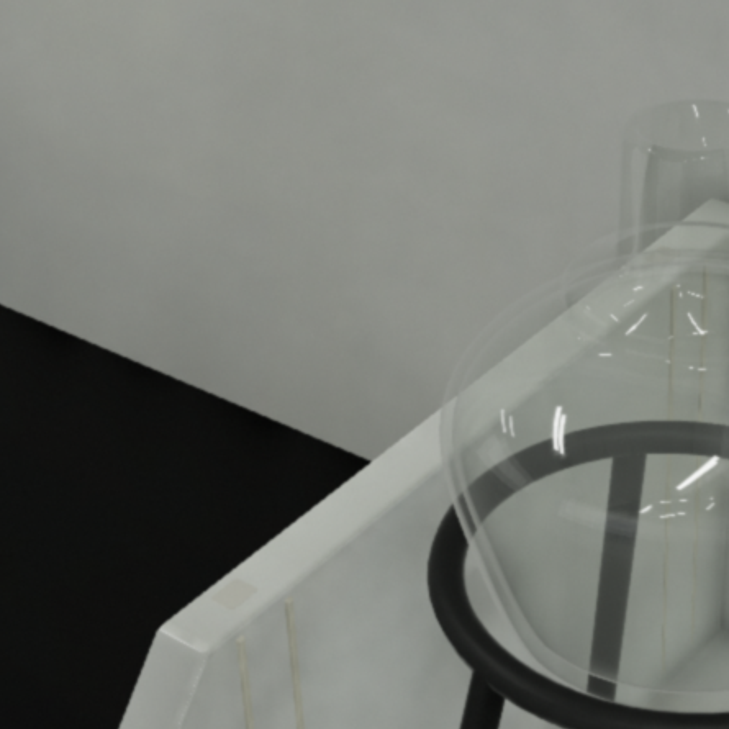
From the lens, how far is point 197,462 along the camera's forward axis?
585 millimetres

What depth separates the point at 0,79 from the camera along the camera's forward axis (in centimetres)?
60.5

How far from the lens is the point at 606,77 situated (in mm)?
474

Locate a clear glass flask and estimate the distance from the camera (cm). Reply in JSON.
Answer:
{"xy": [633, 428], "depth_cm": 30.4}

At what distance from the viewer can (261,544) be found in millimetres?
555

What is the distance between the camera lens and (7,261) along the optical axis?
0.644 meters

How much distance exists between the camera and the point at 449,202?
0.520 m

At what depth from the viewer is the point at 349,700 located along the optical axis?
1.287 feet
